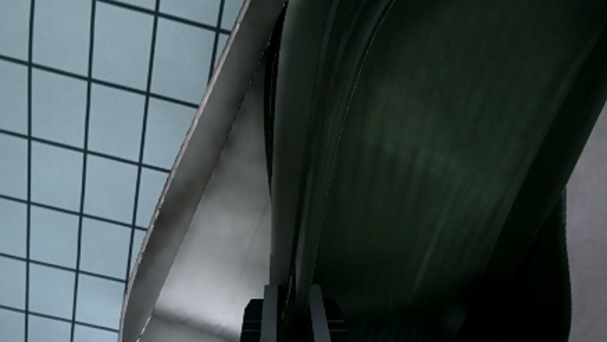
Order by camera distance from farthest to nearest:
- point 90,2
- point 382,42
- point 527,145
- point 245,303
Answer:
point 245,303 → point 90,2 → point 527,145 → point 382,42

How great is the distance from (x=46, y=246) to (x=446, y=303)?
0.27 metres

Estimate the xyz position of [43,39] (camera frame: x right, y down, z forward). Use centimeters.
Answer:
(-16.2, -8.1, 18.7)

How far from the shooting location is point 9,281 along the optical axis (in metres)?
0.23

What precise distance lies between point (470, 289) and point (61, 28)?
0.27 metres

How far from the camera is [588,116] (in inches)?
3.68

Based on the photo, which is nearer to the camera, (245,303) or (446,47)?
(446,47)

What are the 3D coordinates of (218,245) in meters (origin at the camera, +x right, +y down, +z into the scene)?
(-0.063, 0.054, 0.223)

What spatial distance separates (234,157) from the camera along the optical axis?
0.21 m

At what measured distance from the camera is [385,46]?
72mm

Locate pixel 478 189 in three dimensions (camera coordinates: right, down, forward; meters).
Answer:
(0.059, 0.007, 0.113)

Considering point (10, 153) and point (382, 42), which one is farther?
point (10, 153)

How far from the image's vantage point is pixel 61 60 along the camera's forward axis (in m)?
0.19

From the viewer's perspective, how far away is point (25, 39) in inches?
7.34

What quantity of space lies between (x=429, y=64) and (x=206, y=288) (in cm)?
21.8

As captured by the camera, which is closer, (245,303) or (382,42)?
(382,42)

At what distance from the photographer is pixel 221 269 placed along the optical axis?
0.748ft

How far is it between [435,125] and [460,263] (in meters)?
0.08

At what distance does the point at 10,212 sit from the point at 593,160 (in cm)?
38.0

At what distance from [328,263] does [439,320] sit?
9.2 cm

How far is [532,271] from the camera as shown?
0.409 feet

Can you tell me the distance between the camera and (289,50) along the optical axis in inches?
2.90

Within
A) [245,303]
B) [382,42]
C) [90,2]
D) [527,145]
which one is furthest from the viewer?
[245,303]
